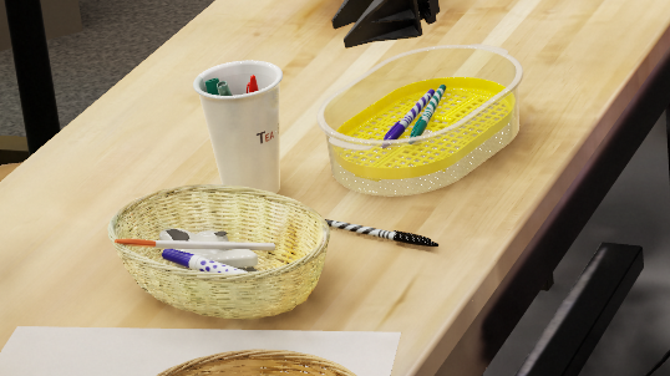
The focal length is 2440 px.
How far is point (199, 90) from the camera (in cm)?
251.0
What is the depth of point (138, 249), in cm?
248.0
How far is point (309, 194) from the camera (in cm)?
257.1
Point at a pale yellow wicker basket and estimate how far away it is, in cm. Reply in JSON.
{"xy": [223, 301], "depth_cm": 230.8}
